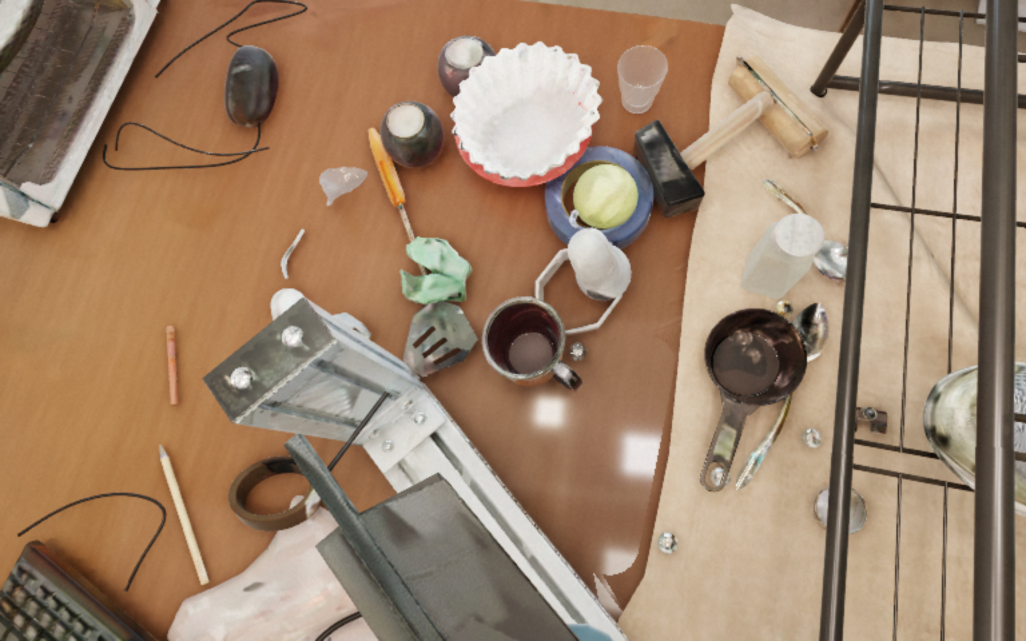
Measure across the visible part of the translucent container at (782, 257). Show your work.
Actual size ≈ 5.2 cm
Edge pixels: (760, 240), (806, 273)
Size in pixels = √((806 − 760)² + (273 − 240)²) = 57 px
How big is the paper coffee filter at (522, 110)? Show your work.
Actual size ≈ 14.9 cm
Edge pixels: (470, 155), (579, 64)
Size in pixels = √((579 − 470)² + (155 − 64)²) = 142 px
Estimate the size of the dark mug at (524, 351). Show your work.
Actual size ≈ 7.1 cm
Edge pixels: (489, 363), (564, 338)
Size in pixels = √((564 − 489)² + (363 − 338)²) = 79 px
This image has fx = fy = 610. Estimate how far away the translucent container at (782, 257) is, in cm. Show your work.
Distance from the camera = focal length × actual size ÷ size in pixels = 610 × 5.2 ÷ 57 = 55.6 cm
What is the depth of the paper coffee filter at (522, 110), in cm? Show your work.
Distance from the camera = focal length × actual size ÷ size in pixels = 610 × 14.9 ÷ 142 = 64.0 cm
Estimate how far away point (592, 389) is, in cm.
61.8
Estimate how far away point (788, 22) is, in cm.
158.0
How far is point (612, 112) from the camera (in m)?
0.694
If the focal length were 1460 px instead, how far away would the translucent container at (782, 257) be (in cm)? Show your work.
Distance from the camera = focal length × actual size ÷ size in pixels = 1460 × 5.2 ÷ 57 = 133.2 cm
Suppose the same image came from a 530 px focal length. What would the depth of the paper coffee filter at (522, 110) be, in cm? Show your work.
Distance from the camera = focal length × actual size ÷ size in pixels = 530 × 14.9 ÷ 142 = 55.6 cm
